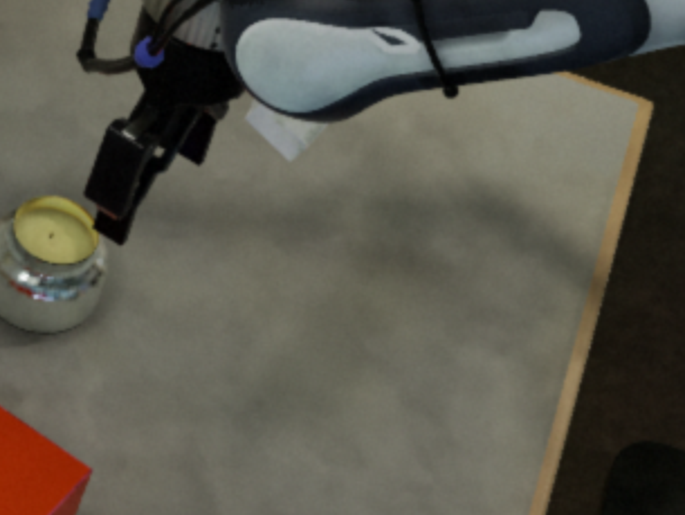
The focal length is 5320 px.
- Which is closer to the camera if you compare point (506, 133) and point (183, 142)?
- Point (183, 142)
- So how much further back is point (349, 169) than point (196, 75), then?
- About 0.51 m
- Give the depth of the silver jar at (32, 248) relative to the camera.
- About 3.47 m
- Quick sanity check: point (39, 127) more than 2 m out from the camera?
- Yes
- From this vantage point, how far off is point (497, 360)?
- About 3.57 m
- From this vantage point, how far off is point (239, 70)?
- About 2.99 m
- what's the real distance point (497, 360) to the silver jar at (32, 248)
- About 0.33 m
